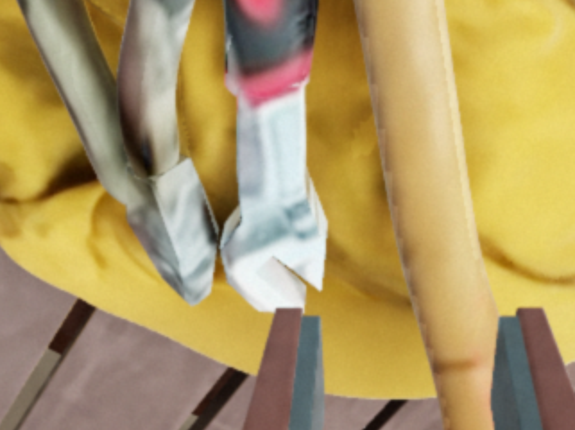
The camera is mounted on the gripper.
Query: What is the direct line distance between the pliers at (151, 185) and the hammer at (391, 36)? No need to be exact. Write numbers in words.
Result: Three inches.
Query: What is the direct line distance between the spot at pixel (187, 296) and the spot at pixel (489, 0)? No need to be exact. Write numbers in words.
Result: Five inches.
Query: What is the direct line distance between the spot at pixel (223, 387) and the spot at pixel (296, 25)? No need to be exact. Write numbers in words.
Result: Ten inches.
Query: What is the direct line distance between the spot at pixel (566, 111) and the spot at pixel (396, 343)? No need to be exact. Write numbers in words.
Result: Four inches.
